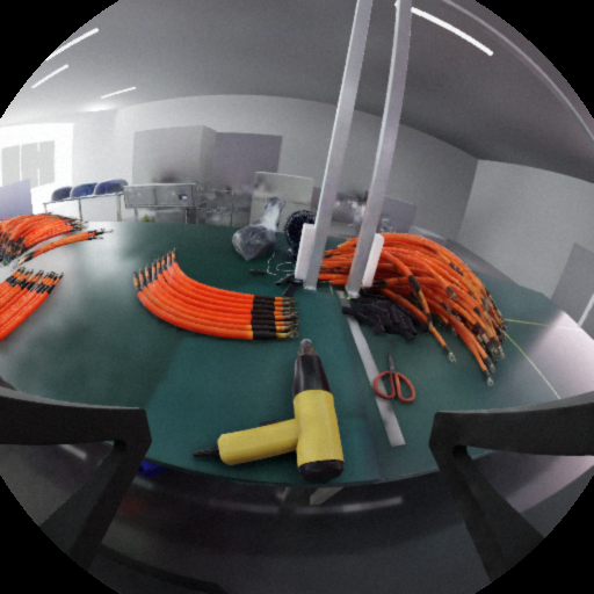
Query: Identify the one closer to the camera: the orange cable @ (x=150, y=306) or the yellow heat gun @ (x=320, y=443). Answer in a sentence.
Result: Looking at the orange cable @ (x=150, y=306) and the yellow heat gun @ (x=320, y=443), the camera sits closer to the yellow heat gun.
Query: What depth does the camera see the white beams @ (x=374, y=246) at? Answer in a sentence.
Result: The distance between the lens and the white beams @ (x=374, y=246) is 69.0 centimeters.
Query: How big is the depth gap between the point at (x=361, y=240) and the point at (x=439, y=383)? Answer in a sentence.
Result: The range offset of the point at (x=361, y=240) beyond the point at (x=439, y=383) is 22.5 centimeters.
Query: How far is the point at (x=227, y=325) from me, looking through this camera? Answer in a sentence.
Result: The point at (x=227, y=325) has a depth from the camera of 51.8 centimeters.
